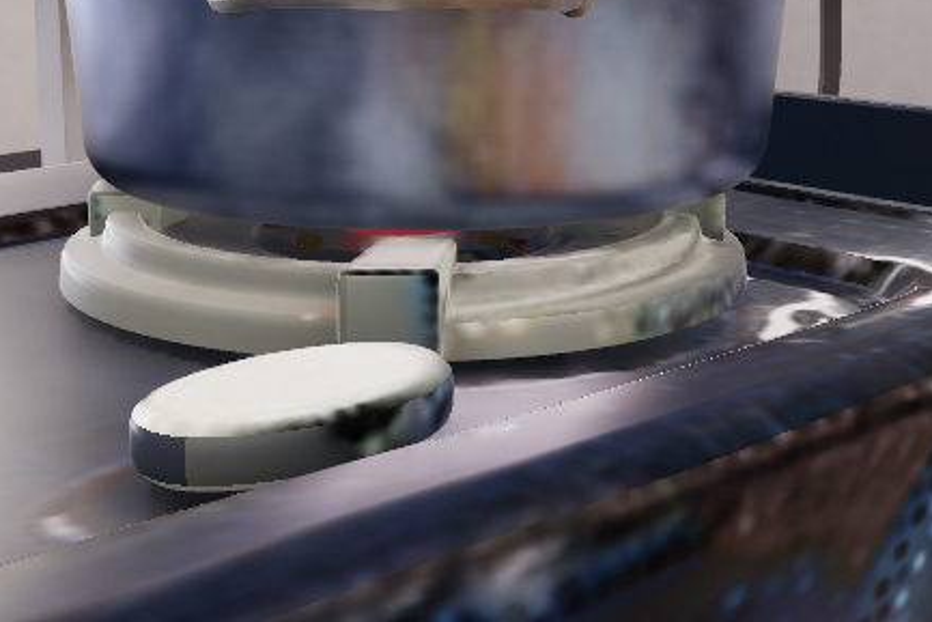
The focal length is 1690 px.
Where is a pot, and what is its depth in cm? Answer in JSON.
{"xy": [379, 85], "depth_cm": 17.4}
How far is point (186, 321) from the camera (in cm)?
17.8
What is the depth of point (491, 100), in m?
0.175
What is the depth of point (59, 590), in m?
0.110
